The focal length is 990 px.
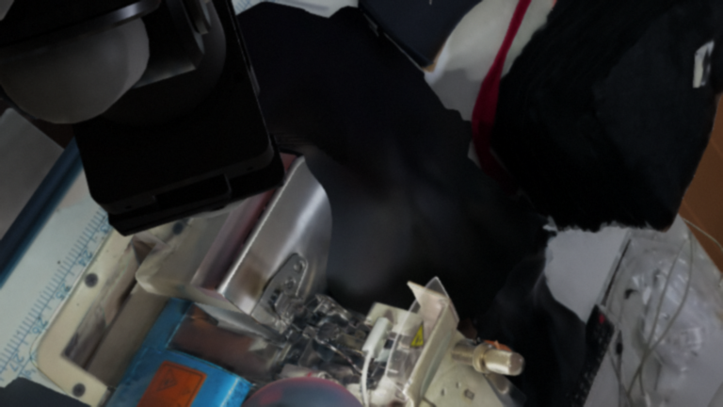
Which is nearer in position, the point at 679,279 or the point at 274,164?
the point at 274,164

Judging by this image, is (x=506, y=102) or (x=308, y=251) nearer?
(x=308, y=251)

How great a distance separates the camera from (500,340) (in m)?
0.800

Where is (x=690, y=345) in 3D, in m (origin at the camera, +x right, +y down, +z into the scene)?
(0.362, 0.156, 1.091)

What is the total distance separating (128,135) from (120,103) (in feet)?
0.072

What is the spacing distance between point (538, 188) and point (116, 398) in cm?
43.3

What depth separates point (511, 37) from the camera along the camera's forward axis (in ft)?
2.933

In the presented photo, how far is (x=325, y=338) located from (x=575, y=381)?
0.400m

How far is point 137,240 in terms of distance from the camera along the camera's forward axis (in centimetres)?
72.6

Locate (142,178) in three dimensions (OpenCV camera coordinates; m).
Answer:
(-0.076, -0.009, 0.345)

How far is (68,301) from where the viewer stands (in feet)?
2.054

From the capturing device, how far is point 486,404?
58.6 cm

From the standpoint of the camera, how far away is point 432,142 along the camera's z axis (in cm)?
70.6

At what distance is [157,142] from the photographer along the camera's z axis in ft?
1.145

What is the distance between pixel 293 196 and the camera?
61.8 centimetres

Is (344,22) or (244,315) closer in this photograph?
(244,315)

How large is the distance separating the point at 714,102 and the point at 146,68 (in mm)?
708

